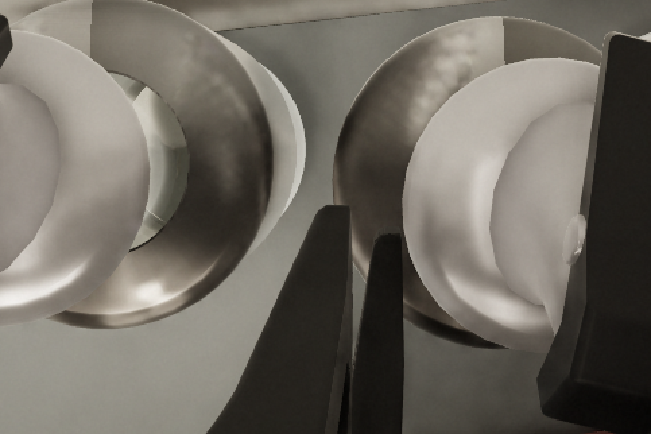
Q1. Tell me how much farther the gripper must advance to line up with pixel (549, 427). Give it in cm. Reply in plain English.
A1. For the fingertips to be even with pixel (549, 427), the arm must advance 7.0 cm.

